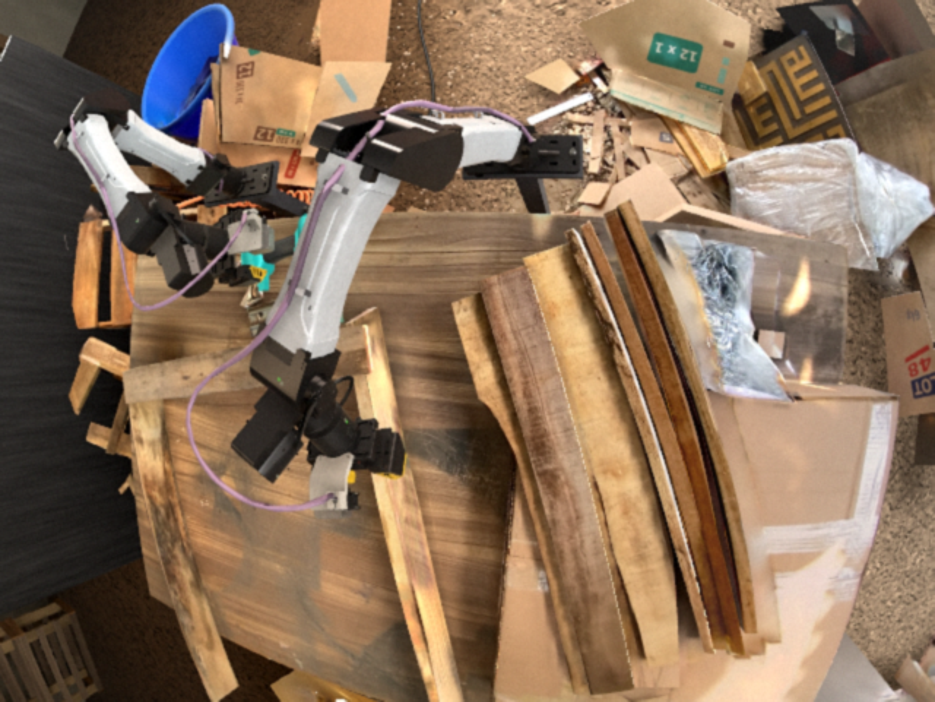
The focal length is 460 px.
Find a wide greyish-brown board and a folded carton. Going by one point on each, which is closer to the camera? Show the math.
Wide greyish-brown board: pixel (585, 563), depth ≈ 58.0 cm
Folded carton: pixel (273, 104), depth ≈ 136.4 cm
Depths: 58.0 < 136.4
Closer to the camera: wide greyish-brown board
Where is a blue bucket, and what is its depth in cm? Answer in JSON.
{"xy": [186, 51], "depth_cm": 132.5}
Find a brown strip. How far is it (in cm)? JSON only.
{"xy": [652, 395], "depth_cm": 55.7}
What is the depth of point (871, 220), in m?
0.889
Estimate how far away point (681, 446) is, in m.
0.548
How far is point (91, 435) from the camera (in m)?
1.268
